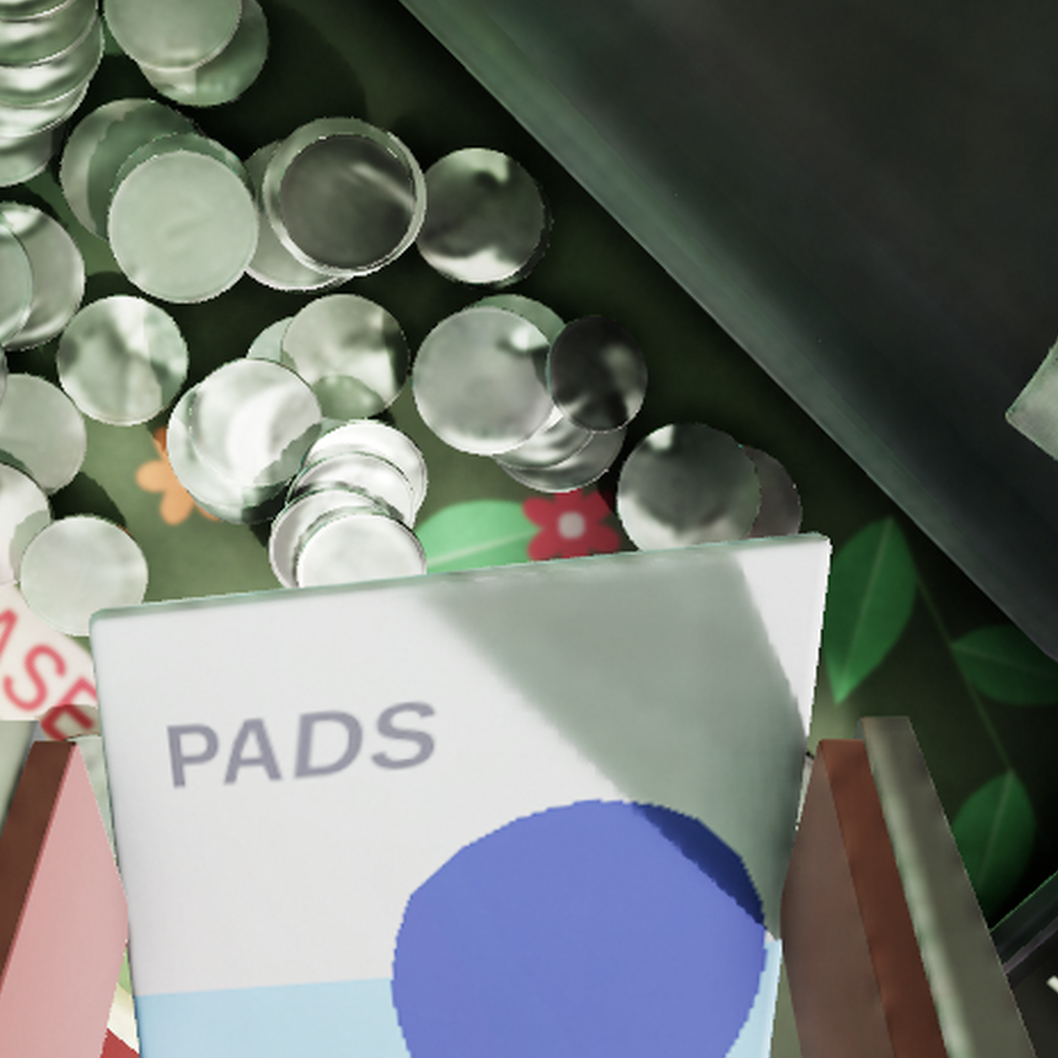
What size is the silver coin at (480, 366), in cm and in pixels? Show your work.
Physical size ~ 2.5 cm
Edge pixels: (478, 307), (484, 453)
Size in the image = sqrt((484 - 478)**2 + (453 - 307)**2) = 146 px
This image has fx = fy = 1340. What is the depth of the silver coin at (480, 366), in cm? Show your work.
Distance = focal length * physical size / size in the image = 1340 * 2.5 / 146 = 22.9 cm
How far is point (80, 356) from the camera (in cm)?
22.7
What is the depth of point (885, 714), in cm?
23.7
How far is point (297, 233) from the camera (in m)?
0.216
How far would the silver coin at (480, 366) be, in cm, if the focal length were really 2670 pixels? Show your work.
Distance = focal length * physical size / size in the image = 2670 * 2.5 / 146 = 45.7 cm
